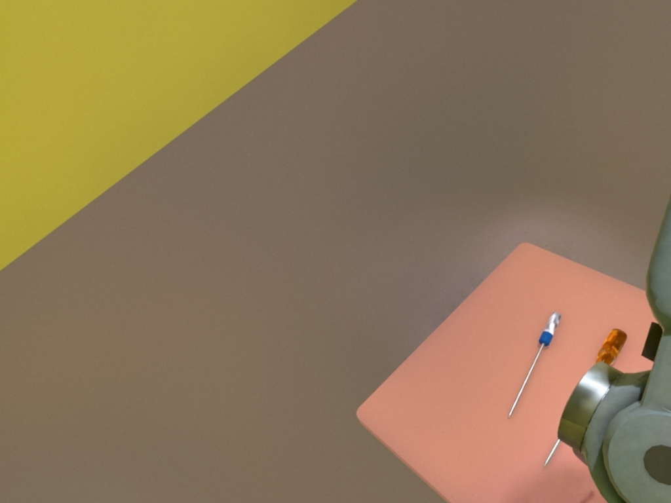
(1) How much extra distance from the camera does the silver handled screwdriver at (551, 327) have compared with pixel (641, 439)?
A) 1166 mm
B) 494 mm
C) 322 mm
D) 759 mm
Solution: B
(2) Can you measure the orange handled screwdriver at (611, 353) to the silver handled screwdriver at (551, 327)?
A) 88 mm
B) 25 mm
C) 47 mm
Solution: A
(3) How far from the camera would you say the orange handled screwdriver at (611, 353) is?
A) 1338 mm
B) 364 mm
C) 698 mm
D) 2565 mm
Solution: C
(4) Find the distance between pixel (669, 384) and the camera.
A) 512 mm
B) 264 mm
Solution: B
(5) Say the depth of pixel (654, 481).
A) 1845 mm
B) 498 mm
C) 958 mm
D) 259 mm
Solution: D
(6) What distance separates pixel (632, 384) from the camera?
A) 290 mm
B) 409 mm
Solution: A
(7) Estimate the true distance between pixel (632, 384) and pixel (612, 376).
A) 68 mm
B) 20 mm
C) 37 mm
Solution: B
(8) Work out how far pixel (612, 376) is from the camera's viewpoint.
A) 310 mm
B) 505 mm
Solution: A
